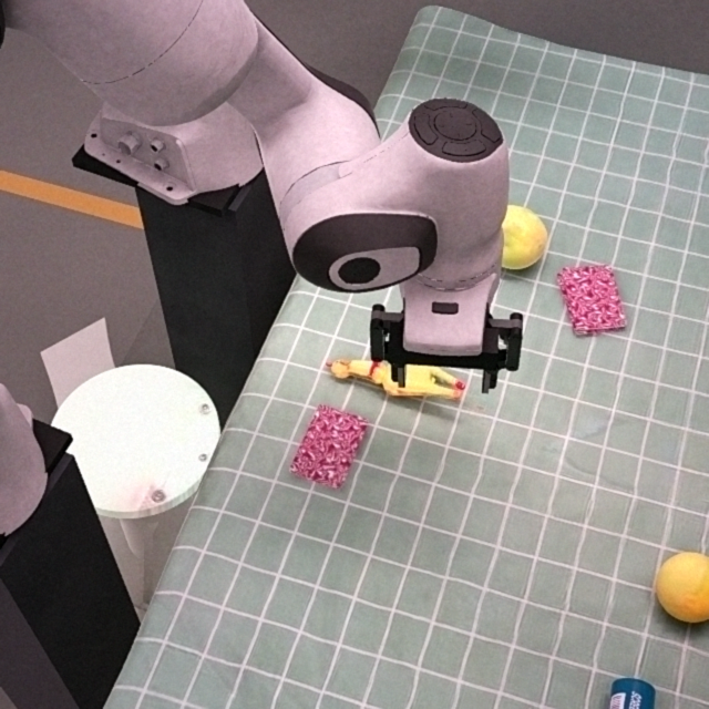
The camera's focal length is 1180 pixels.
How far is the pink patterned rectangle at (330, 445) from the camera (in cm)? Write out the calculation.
Actual size ≈ 5.6 cm
Edges: (304, 435), (354, 455)
Size in the image = √((354 − 304)² + (455 − 435)²) = 54 px
Distance from the camera = focal length × actual size / size in the image = 1180 × 5.6 / 54 = 122.4 cm
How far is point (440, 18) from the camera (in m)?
1.579
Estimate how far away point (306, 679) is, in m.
1.067
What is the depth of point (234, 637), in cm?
109.0
